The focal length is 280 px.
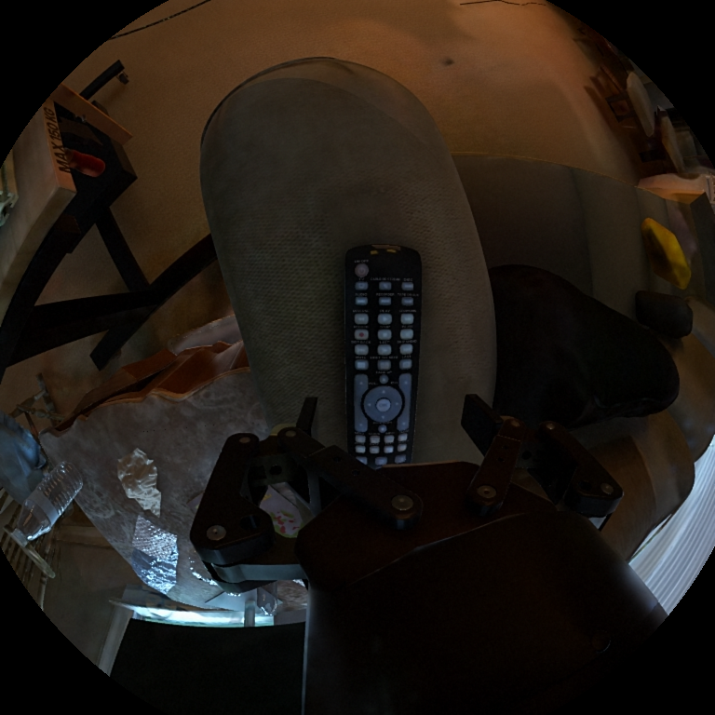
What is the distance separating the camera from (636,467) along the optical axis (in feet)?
1.01

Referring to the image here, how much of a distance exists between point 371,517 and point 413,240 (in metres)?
0.18

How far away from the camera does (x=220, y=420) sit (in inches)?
13.27

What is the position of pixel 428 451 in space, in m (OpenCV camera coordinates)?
(0.062, 0.081, 0.228)

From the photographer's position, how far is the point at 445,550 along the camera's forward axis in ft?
0.11

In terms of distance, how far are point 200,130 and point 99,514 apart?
1152mm

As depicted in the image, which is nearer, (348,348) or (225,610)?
(348,348)

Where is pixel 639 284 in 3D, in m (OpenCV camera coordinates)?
(1.015, -0.263, 0.610)

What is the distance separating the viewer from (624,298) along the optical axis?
0.60 meters

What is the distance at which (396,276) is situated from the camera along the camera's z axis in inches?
6.46

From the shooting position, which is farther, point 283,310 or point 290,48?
point 290,48

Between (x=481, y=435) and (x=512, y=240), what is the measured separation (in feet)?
1.66

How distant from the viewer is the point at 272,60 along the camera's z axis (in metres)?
0.58

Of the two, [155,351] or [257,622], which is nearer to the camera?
[257,622]

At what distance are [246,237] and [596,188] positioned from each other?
94.2 centimetres

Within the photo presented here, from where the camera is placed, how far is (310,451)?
9.6cm

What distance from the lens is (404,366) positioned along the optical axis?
176mm
